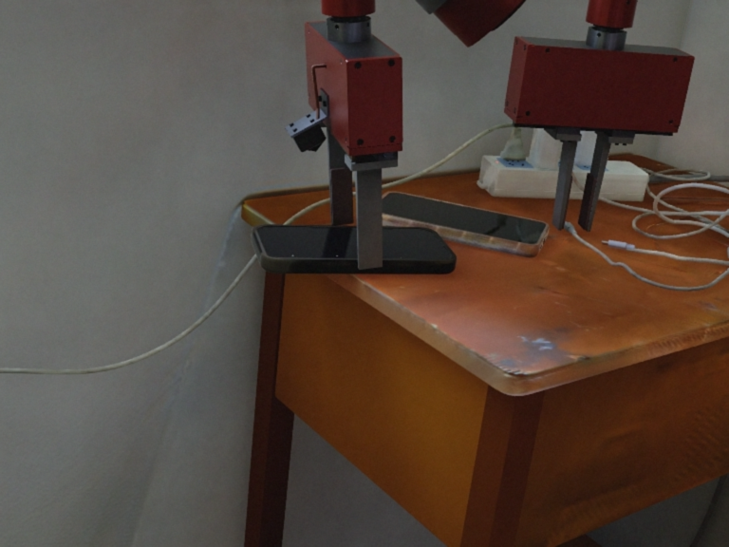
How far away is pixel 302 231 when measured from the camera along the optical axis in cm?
92.3

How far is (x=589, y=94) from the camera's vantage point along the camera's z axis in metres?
0.96

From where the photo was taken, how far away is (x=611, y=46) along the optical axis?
3.124 feet

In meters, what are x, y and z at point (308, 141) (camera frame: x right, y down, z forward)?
(-0.046, -0.109, 0.853)

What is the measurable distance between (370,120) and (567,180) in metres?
0.29

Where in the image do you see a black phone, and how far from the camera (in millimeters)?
(403, 243), 922 millimeters

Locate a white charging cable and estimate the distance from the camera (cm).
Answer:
[658, 213], 106.2 cm

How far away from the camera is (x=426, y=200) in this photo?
1.04m

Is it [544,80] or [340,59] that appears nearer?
[340,59]

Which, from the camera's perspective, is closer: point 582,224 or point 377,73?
point 377,73

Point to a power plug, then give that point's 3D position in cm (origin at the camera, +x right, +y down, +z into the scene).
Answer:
(514, 147), at (16.3, -13.7, 113.2)

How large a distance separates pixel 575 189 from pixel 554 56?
0.23 m

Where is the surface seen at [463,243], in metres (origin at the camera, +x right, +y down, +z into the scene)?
(0.093, -0.028, 0.973)

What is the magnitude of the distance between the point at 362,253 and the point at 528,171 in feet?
1.07

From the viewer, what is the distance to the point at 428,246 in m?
0.92

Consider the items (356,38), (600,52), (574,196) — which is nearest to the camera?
(356,38)

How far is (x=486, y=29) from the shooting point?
0.54m

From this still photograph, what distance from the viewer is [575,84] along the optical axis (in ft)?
3.14

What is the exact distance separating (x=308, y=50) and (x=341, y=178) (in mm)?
116

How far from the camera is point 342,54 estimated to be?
0.78 m
